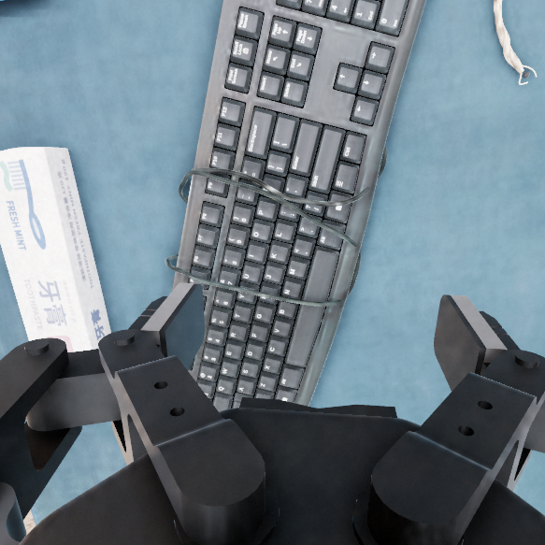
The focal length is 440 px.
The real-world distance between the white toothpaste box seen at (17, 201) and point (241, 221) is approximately 18.6 cm.
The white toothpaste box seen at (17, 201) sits 37.5 cm from the camera.
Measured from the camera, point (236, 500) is 5.5 cm away.
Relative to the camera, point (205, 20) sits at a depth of 36.0 cm.
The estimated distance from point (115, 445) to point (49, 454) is 41.8 cm.
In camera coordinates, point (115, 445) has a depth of 47.2 cm.
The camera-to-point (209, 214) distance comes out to 37.5 cm.
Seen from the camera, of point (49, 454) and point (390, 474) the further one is point (49, 454).
